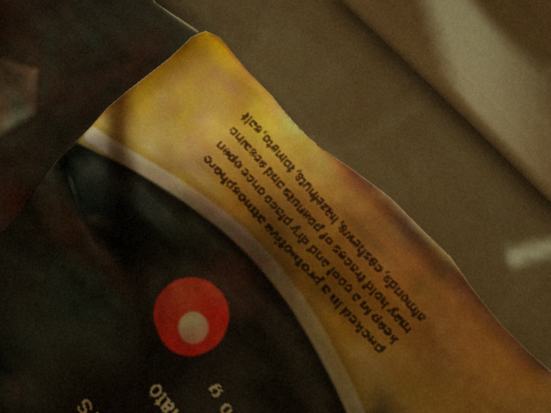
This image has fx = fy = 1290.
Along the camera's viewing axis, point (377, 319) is 28.3 cm out.
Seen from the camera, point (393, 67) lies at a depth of 42.0 cm.
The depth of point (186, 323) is 28.6 cm.
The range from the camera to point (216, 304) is 28.5 cm.
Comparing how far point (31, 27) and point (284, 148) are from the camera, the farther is point (31, 27).
